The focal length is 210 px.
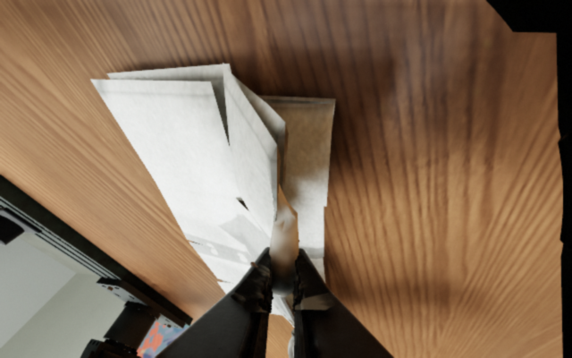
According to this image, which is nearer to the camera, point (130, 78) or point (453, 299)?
point (130, 78)

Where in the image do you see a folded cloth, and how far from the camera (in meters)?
(252, 149), 0.087 meters

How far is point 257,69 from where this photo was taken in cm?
11.1

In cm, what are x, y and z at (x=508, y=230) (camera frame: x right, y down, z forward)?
(15.4, 3.5, 14.2)

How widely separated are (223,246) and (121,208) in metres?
0.137

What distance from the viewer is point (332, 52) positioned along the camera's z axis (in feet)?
0.325

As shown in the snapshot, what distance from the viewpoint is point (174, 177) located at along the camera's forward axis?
0.155 metres

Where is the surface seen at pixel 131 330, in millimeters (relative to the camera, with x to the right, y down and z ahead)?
(-274, 269, 365)

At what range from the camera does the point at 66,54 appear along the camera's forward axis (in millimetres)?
129

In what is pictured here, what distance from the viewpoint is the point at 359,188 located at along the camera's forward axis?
14.6 centimetres

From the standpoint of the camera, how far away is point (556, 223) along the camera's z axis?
13.1 cm

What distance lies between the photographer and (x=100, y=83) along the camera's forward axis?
0.118m

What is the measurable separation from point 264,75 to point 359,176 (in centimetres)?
8.7

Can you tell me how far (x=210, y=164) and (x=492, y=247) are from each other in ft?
0.703

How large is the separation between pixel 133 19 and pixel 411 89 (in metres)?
0.148

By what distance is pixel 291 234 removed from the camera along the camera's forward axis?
82mm

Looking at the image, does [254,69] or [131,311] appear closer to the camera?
[254,69]
